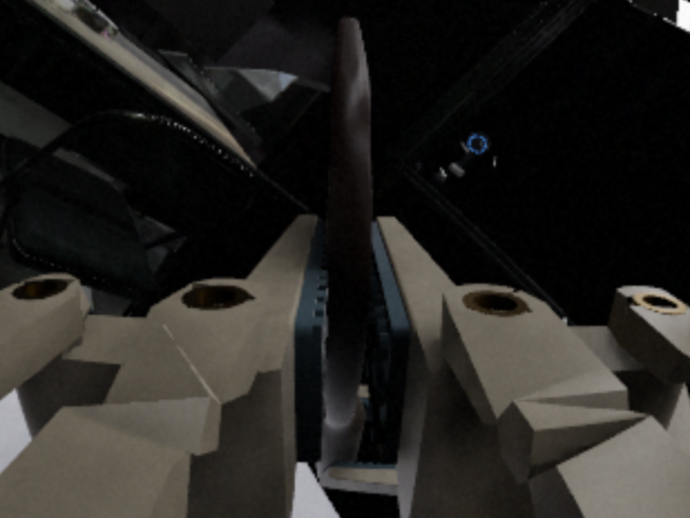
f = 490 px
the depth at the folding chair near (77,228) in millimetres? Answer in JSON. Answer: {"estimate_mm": 927}
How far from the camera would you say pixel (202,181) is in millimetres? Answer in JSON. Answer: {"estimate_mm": 872}
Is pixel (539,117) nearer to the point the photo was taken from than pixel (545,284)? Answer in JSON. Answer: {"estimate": false}
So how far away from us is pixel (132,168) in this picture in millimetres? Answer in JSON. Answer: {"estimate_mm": 802}
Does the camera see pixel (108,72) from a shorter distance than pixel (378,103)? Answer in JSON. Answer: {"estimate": true}
